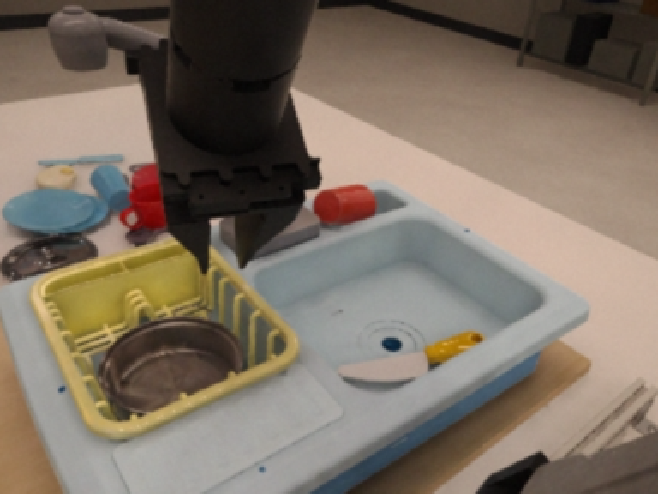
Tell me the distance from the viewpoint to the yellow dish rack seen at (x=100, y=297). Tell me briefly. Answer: I'd estimate 45 centimetres.
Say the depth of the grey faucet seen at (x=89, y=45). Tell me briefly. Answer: Depth: 35 centimetres.
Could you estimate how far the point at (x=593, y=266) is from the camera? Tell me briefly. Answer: Roughly 69 centimetres.
